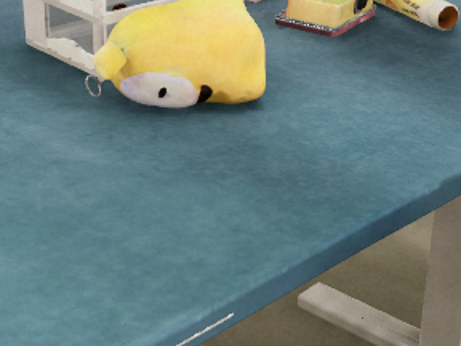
| the yellow sponge block located at (312, 0) ↔ the yellow plush toy located at (170, 42) distance | 1.1 ft. |
| the yellow plush toy located at (170, 42)_width | 0.3 ft. |
| more distant: the yellow sponge block located at (312, 0) or the yellow plush toy located at (170, 42) | The yellow sponge block. |
| the flat pink case located at (336, 32) depth value | 4.3 ft. |
